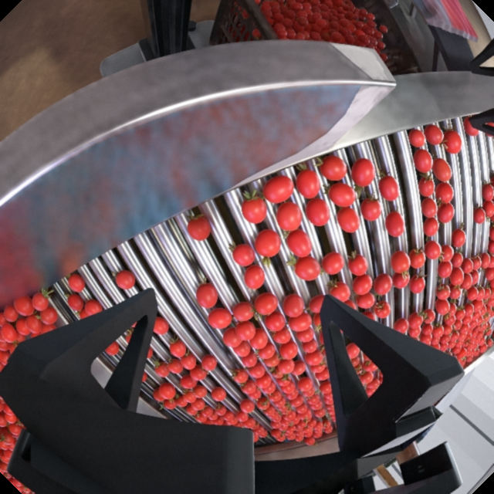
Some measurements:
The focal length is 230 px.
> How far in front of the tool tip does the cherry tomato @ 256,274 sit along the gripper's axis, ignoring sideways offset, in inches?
The cherry tomato @ 256,274 lies ahead of the gripper tips, along the gripper axis, by 4.8 in.
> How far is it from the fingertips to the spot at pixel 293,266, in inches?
Measured at the fingertips, my distance to the spot at pixel 293,266 is 6.6 in.
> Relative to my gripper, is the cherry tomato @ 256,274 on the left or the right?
Aligning the TCP with the cherry tomato @ 256,274 requires a shift to the right.
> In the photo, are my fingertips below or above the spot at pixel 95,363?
The fingertips appear above the spot at pixel 95,363 in the photo.
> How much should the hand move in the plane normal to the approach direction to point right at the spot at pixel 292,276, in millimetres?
The alignment correction needed for the spot at pixel 292,276 in the tool frame is 60 mm right and 84 mm down.
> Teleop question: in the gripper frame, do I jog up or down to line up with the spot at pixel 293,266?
For pointing at the spot at pixel 293,266, the required vertical shift in the gripper frame is down.
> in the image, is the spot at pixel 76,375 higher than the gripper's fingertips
No.
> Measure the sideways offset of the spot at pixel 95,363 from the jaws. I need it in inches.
The lateral offset of the spot at pixel 95,363 from the gripper fingertips is 9.9 in left.
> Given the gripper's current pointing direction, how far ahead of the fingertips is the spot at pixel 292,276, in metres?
The spot at pixel 292,276 lies ahead of the gripper tips, along the gripper axis, by 0.140 m.
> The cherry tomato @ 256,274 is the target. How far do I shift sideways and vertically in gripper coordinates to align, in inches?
The in-plane displacement from the gripper axis to the cherry tomato @ 256,274 amounts to 0.6 in right and 2.6 in down.
